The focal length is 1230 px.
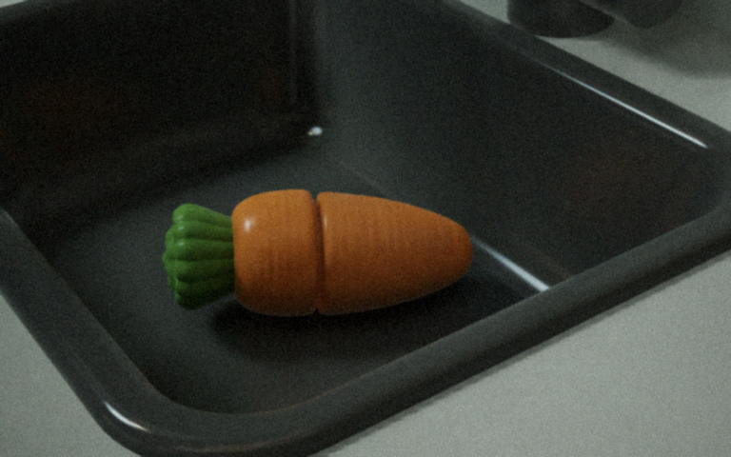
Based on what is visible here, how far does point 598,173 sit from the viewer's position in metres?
0.35

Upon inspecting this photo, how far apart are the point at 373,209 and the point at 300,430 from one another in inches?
5.18

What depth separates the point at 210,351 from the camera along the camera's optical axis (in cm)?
35.7

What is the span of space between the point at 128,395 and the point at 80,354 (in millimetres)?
18

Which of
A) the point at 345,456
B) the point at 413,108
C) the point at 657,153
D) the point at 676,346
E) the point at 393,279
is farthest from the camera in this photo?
the point at 413,108

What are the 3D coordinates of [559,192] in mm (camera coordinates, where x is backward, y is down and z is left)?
(-363, -11, -57)

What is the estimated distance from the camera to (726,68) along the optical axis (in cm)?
36.1

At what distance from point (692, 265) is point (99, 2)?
23.6 centimetres

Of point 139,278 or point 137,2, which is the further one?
point 137,2

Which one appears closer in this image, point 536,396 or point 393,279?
point 536,396

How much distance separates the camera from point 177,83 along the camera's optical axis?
0.44 meters

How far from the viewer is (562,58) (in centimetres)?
36.0

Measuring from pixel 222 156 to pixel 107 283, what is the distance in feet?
0.27

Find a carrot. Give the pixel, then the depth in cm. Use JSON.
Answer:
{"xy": [373, 268], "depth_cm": 34.8}

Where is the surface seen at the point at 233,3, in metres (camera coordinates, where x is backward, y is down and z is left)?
(-0.448, -0.082, 0.048)

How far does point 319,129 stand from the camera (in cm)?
45.9

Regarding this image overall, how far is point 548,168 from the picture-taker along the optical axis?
365 mm

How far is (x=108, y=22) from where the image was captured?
0.42m
